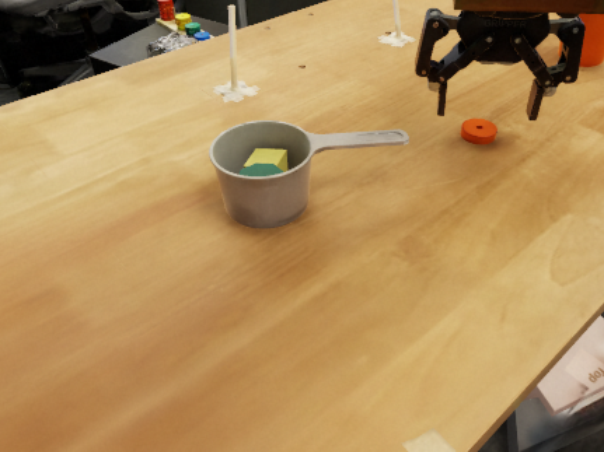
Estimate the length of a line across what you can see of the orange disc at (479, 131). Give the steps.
Real size ≈ 3.7 cm
Opposite edges: (461, 131), (497, 131)
Apparent size = 497 − 461 = 36 px
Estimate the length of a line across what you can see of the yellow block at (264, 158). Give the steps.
Real size ≈ 3.3 cm
Opposite edges: (249, 157), (287, 161)
Apparent size = √((287 − 249)² + (161 − 157)²) = 38 px
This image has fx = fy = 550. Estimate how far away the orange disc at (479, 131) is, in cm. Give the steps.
Depth = focal length × real size / apparent size = 550 × 3.7 / 36 = 56.5 cm
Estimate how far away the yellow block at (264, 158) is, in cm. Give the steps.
Depth = focal length × real size / apparent size = 550 × 3.3 / 38 = 47.8 cm
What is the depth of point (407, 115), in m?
0.62
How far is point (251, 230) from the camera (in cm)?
47.1
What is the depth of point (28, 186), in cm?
51.5
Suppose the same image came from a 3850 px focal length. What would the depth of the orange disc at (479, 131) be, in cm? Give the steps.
Depth = focal length × real size / apparent size = 3850 × 3.7 / 36 = 395.7 cm
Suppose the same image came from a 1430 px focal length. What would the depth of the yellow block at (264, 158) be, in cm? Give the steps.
Depth = focal length × real size / apparent size = 1430 × 3.3 / 38 = 124.2 cm
